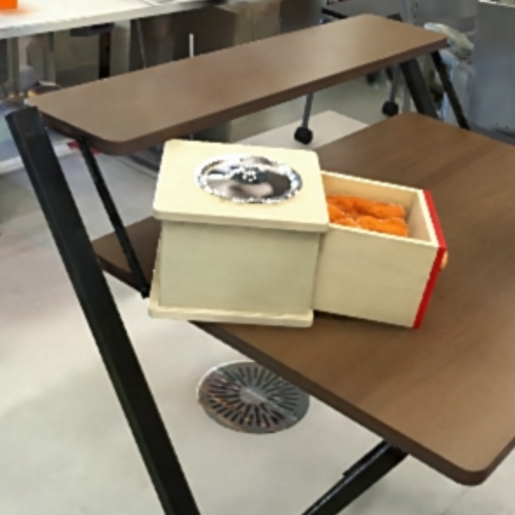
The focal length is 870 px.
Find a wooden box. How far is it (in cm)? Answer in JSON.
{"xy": [303, 261], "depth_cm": 75.8}
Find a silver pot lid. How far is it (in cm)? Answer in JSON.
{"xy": [284, 183], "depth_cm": 78.9}
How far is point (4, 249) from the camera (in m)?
2.191
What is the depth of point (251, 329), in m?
0.775
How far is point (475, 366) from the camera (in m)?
0.757
